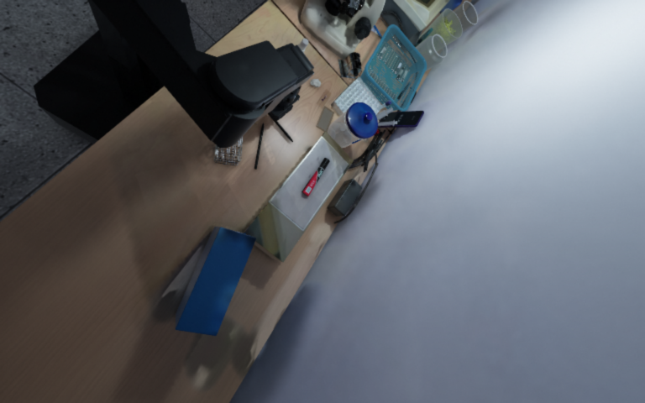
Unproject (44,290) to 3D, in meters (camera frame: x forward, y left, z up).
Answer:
(0.539, 0.569, -0.183)

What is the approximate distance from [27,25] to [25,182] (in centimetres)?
79.2

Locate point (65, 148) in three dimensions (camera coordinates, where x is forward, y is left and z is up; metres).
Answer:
(1.322, 1.294, 0.268)

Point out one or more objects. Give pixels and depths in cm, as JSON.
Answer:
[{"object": "long rectangular box", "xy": [275, 238], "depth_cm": 70.1}, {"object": "blue round lid", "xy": [358, 117], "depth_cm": 78.5}, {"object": "blue carton", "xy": [219, 257], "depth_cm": 58.8}, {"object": "empty clear tub", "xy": [467, 15], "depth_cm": 119.7}, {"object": "blue plastic basket", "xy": [412, 50], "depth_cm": 108.2}]

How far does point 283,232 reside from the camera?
71.3 cm

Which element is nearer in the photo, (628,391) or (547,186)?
(628,391)

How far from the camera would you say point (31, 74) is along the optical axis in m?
1.29

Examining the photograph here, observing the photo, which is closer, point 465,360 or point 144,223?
point 465,360

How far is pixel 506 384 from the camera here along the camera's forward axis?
290 mm

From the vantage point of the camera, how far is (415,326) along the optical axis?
0.42 metres

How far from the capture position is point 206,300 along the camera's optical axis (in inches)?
22.37

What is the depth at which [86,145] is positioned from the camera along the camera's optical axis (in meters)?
1.36

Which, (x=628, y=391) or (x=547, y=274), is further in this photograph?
(x=547, y=274)

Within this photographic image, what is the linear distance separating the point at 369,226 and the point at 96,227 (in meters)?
0.65

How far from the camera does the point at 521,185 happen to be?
443 mm

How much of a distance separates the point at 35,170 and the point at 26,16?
2.558 ft

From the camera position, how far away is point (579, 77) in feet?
1.65

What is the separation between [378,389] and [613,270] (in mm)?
332
